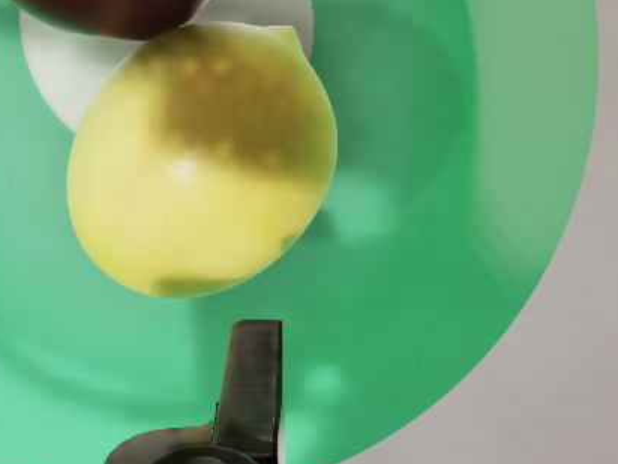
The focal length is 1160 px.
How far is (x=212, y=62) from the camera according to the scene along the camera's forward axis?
222mm

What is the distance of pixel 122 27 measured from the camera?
0.727ft

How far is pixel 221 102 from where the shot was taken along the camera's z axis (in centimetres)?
21.8

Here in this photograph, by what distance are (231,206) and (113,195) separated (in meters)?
0.023

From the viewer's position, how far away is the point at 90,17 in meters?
0.218

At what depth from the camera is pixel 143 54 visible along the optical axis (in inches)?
9.02

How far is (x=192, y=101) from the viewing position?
218 mm

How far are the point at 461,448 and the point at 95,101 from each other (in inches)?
5.41

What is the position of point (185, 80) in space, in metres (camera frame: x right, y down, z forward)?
(-0.024, -0.029, 0.220)

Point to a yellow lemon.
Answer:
(156,213)

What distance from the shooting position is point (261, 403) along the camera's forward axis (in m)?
0.131

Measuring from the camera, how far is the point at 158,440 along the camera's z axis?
13.0cm

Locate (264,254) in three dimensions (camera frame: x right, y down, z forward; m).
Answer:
(-0.009, 0.005, 0.233)
